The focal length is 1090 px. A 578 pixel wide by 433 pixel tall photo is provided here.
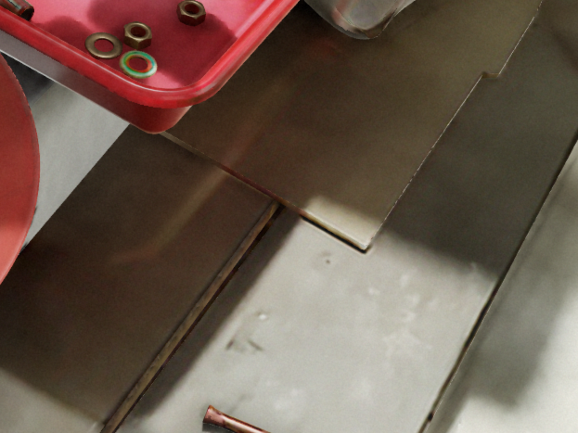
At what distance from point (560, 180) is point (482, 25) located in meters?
0.127

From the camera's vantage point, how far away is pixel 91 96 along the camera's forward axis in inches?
17.69

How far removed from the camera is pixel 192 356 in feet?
1.692

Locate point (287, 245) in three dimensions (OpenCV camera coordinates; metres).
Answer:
(-0.001, 0.015, 0.572)

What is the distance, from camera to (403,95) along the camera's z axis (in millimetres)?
661

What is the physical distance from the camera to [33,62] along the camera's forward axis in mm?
451

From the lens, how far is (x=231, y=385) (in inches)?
20.10

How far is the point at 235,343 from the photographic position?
0.526 meters

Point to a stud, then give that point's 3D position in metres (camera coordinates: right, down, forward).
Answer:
[215,416], at (-0.033, 0.091, 0.489)

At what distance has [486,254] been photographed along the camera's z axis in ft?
1.974

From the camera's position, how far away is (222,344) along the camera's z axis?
524 millimetres

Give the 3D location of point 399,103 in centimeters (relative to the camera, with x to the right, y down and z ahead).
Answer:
(6.6, -6.7, 65.6)
